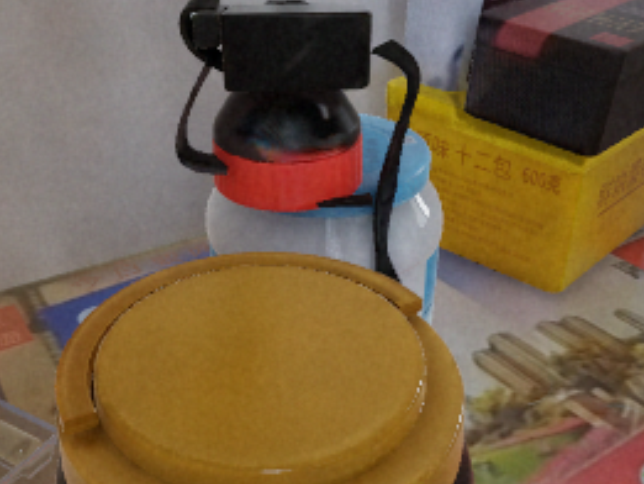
distance from camera to the black box located at [598, 117]:
540 millimeters
line length the black box located at [598, 117] to pixel [238, 480]:
426 millimeters
the black headlamp located at [280, 124] depth value:
377 millimeters
the yellow box located at [526, 203] camera depth:
607 millimeters
pixel [531, 351] z-depth:
561 millimeters
pixel [238, 480] depth estimate:
196 millimeters
estimated depth of pixel [492, 356]:
555 millimeters
pixel [371, 191] range from camera:
414 millimeters
